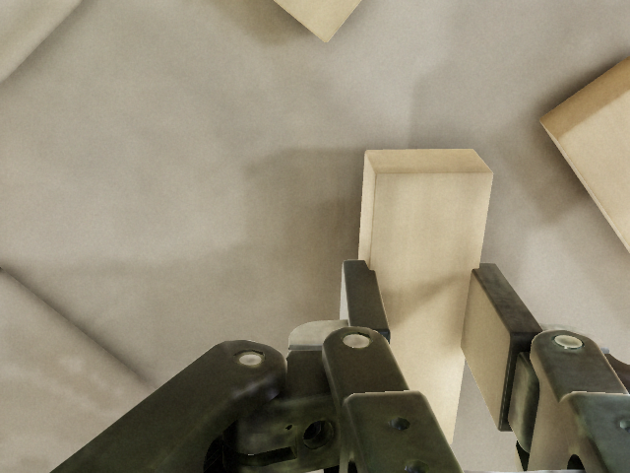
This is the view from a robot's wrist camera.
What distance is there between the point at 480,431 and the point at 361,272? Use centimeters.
9.6 cm.
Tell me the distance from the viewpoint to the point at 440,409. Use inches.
7.1 in.
